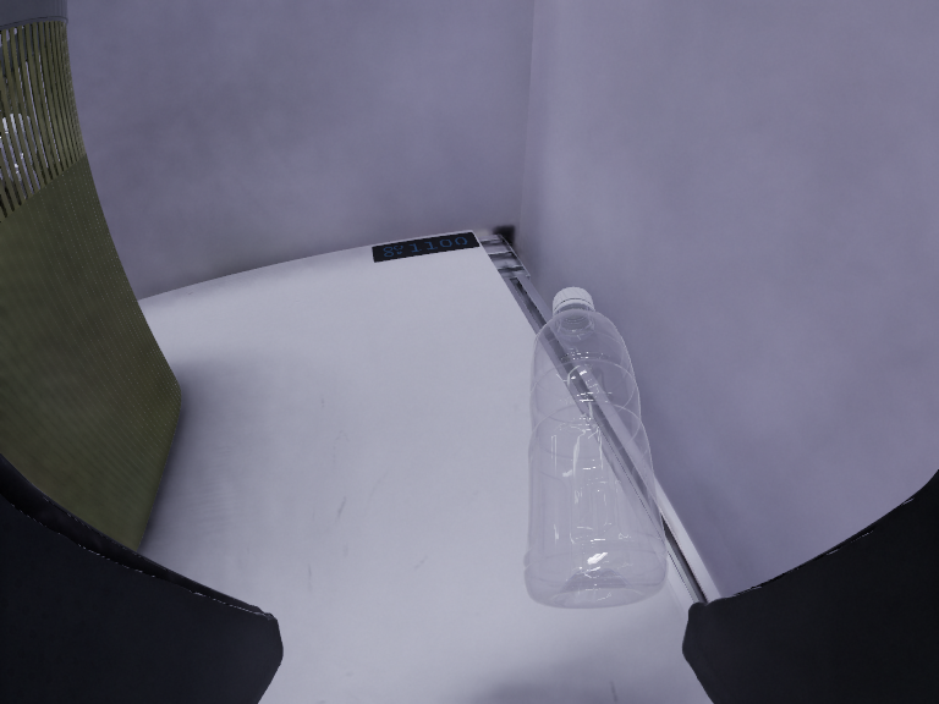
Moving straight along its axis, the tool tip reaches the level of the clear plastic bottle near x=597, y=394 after 13.5cm.
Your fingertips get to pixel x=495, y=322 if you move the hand 1.8cm to the right, 7.7cm up and 27.1cm forward.
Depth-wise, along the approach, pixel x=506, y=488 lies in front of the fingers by 16.7cm.
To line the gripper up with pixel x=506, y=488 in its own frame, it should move 1.9cm to the right and 2.7cm down.
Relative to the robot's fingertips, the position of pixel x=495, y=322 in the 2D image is higher.
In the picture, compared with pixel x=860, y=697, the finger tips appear higher.
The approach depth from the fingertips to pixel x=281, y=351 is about 24.8cm.
